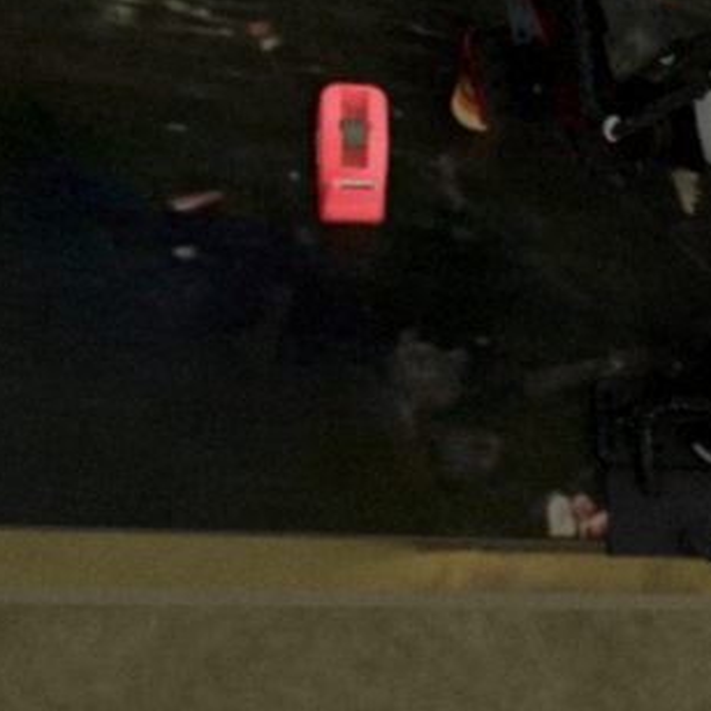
**What's the 3D distance the spot at pixel (x=698, y=487) to the pink tape dispenser at (x=341, y=193)?
A: 167 millimetres
B: 347 millimetres**
B

**Please report the distance between the lens and the pink tape dispenser at (x=341, y=193).
A: 239 millimetres
B: 550 millimetres
C: 835 millimetres
D: 363 millimetres**
C

**From the camera's viewpoint, is the spot at pixel (x=693, y=119) closer in than the spot at pixel (x=522, y=19)?
A: Yes
B: No**
A

